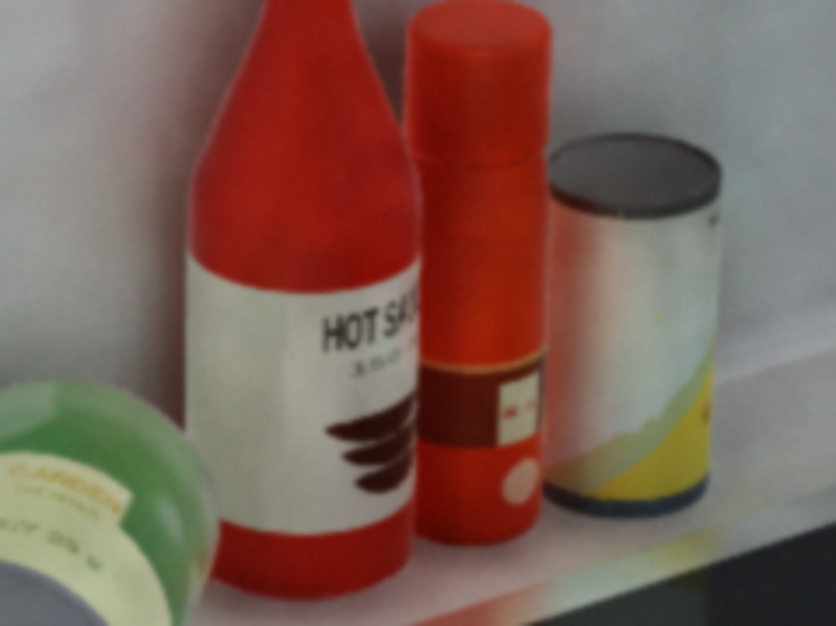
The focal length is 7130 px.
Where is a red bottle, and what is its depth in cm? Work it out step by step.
Pixel: (344, 403)
Edges: (189, 222), (419, 228)
Apparent span = sqrt((419 - 189)**2 + (228 - 222)**2) = 230 px
Physical span ~ 3.2 cm
Depth = focal length * physical span / apparent span = 7130 * 3.2 / 230 = 99.2 cm
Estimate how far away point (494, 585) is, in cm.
102.6
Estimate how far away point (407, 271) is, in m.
1.004
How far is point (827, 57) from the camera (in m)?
1.082
